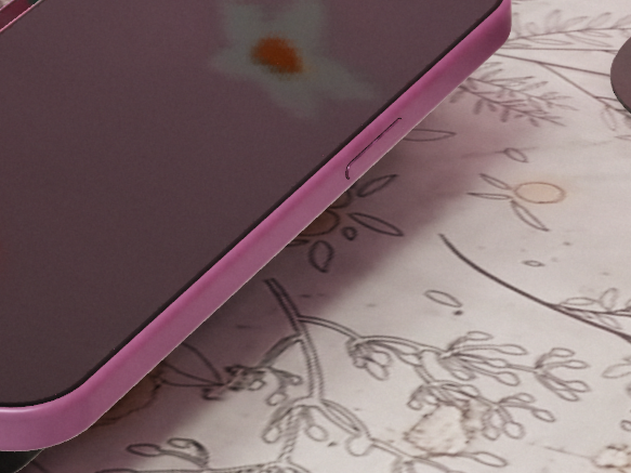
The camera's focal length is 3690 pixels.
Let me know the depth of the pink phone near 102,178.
57.7 centimetres
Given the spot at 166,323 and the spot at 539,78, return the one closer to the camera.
the spot at 166,323
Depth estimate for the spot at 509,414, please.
57.0 centimetres
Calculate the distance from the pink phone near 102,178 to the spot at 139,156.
0.8 centimetres
